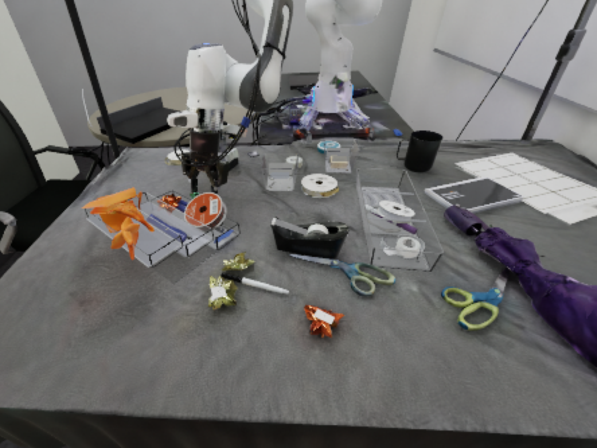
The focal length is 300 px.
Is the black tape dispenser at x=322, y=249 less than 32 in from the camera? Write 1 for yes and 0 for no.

1

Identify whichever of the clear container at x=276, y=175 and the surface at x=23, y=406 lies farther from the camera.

the clear container at x=276, y=175

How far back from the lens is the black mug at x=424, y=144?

36.3 in

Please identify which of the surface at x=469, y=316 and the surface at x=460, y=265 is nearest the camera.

the surface at x=469, y=316

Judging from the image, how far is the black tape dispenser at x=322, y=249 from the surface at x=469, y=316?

10.8 in

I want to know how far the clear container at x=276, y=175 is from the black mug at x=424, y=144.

16.8 in

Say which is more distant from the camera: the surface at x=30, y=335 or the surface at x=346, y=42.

the surface at x=346, y=42

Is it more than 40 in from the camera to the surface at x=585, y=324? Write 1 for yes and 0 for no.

0

